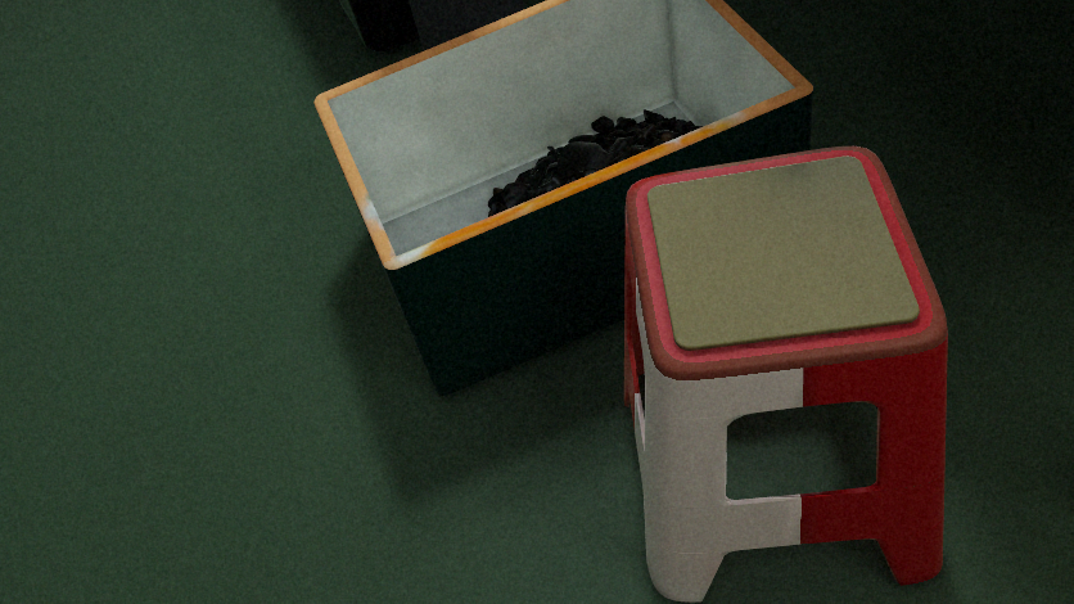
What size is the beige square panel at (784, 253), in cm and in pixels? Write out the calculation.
True size ≈ 23.0 cm
Edges: (661, 273), (891, 237)
Size in pixels = √((891 - 661)² + (273 - 237)²) = 233 px
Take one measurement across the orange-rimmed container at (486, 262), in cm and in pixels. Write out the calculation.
True size ≈ 63.9 cm
Edges: (375, 248), (795, 69)
Size in pixels = √((795 - 375)² + (248 - 69)²) = 457 px
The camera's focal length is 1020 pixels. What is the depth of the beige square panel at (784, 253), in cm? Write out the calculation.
Depth = focal length · true size / size in pixels = 1020 · 23.0 / 233 = 100.7 cm
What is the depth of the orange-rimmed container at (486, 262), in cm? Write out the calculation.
Depth = focal length · true size / size in pixels = 1020 · 63.9 / 457 = 142.6 cm
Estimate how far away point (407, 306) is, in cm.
142.9
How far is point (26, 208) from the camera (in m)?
2.173
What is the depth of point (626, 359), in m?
1.380
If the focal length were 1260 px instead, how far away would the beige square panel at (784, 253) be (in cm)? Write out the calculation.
Depth = focal length · true size / size in pixels = 1260 · 23.0 / 233 = 124.4 cm
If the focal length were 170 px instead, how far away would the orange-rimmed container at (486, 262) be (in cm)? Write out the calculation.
Depth = focal length · true size / size in pixels = 170 · 63.9 / 457 = 23.8 cm
